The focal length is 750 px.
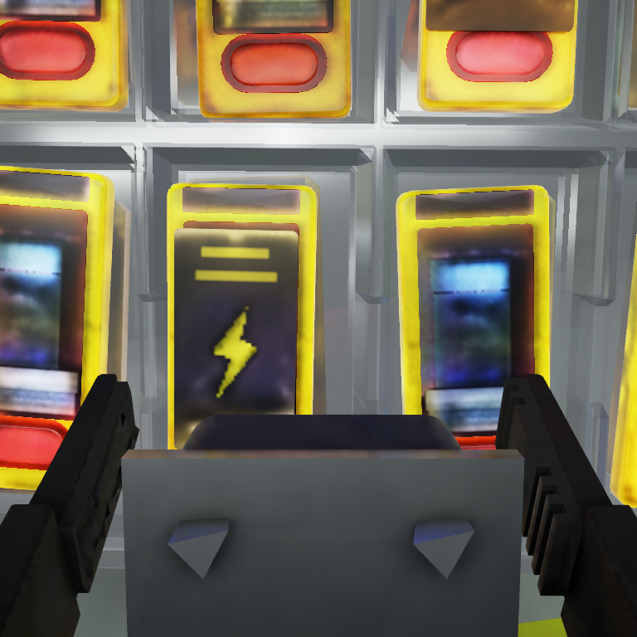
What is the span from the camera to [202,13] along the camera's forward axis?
28.1cm

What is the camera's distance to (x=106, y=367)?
311mm

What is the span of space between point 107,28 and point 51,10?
2.2 centimetres

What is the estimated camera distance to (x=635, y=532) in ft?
0.336

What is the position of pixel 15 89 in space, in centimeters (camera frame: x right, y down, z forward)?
(-11.5, -8.7, 28.5)

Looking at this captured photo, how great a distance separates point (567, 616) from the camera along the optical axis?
0.116 m

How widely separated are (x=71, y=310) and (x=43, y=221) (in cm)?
3.6

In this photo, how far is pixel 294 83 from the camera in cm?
28.4

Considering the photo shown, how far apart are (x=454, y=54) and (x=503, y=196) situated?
5.7 centimetres

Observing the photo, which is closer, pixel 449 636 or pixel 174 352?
pixel 449 636

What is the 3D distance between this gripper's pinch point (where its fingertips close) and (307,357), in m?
0.153

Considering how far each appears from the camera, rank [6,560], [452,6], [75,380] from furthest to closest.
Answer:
[75,380], [452,6], [6,560]

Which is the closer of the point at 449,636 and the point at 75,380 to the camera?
the point at 449,636

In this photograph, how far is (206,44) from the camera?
283 millimetres

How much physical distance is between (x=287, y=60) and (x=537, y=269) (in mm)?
125

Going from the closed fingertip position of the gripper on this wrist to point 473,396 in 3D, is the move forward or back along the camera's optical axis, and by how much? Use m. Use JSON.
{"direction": "forward", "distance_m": 0.154}

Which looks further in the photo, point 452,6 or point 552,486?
point 452,6

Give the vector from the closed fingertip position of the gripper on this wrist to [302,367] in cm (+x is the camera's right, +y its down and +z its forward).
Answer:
(-0.7, 0.2, 15.3)

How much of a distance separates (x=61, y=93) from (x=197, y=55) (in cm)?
5.4

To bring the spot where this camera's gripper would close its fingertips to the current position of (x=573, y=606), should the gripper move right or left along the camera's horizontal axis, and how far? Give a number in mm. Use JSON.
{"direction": "right", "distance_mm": 38}

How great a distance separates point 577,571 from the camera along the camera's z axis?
4.39 inches

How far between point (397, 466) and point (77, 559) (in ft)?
0.259

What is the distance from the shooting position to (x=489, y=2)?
10.94 inches

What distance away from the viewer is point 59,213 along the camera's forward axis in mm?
291

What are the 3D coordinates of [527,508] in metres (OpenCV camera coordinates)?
(0.035, 0.032, 0.126)

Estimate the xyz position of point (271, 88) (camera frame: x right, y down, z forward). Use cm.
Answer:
(-1.8, -8.7, 28.5)

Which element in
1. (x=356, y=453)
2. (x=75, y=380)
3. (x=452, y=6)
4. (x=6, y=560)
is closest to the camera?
(x=356, y=453)
